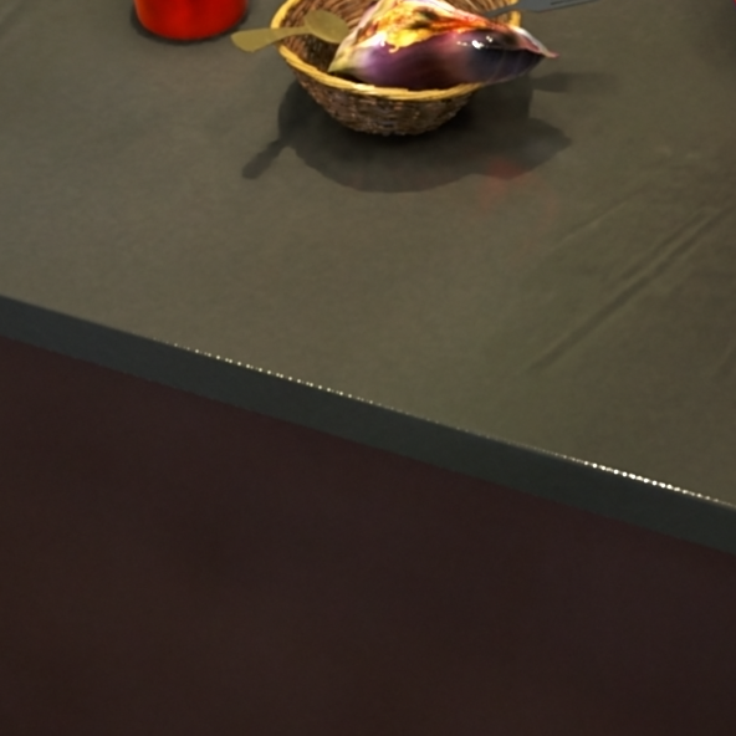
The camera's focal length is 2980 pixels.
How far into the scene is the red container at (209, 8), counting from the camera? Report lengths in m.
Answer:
About 2.20 metres from the camera.
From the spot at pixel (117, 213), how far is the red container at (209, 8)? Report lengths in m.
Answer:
Around 0.22 metres.
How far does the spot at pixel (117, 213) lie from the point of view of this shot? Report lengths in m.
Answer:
Depth: 2.07 metres.
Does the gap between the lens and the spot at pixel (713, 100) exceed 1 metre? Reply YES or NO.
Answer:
YES.
